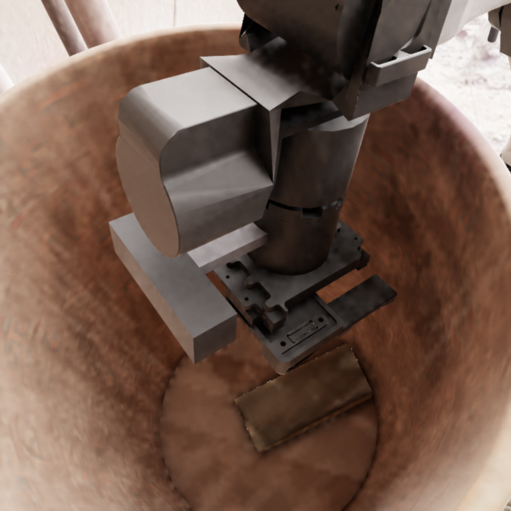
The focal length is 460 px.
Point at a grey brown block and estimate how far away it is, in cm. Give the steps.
Position in the image: (323, 383)
Endpoints: (246, 426), (361, 368)
Size in pixels = √((361 - 246)² + (426 - 368)²) = 129 px
Real size ≈ 14.8 cm
Distance = focal length · real size / size in pixels = 460 · 14.8 / 129 = 52.8 cm
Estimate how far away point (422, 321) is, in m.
0.326
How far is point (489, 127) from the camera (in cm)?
201.7
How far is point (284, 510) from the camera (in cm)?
49.3
